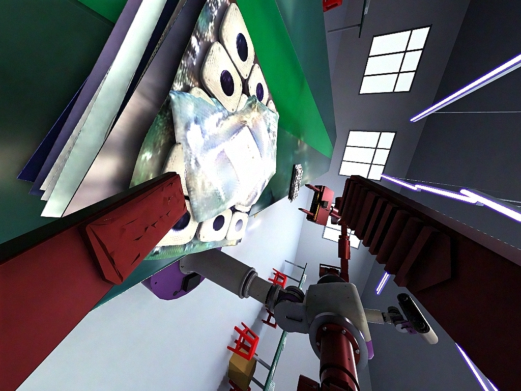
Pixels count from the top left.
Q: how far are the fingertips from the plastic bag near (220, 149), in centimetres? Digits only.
8.1
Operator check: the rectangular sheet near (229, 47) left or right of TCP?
left
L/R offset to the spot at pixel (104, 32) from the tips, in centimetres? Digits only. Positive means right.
-17.2
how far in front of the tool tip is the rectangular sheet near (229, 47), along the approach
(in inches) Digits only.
3.7
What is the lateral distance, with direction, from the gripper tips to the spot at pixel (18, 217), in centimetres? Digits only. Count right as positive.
-22.8
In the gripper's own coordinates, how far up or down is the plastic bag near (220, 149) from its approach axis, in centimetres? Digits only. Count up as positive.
1.3
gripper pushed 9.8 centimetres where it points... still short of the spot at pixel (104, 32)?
yes
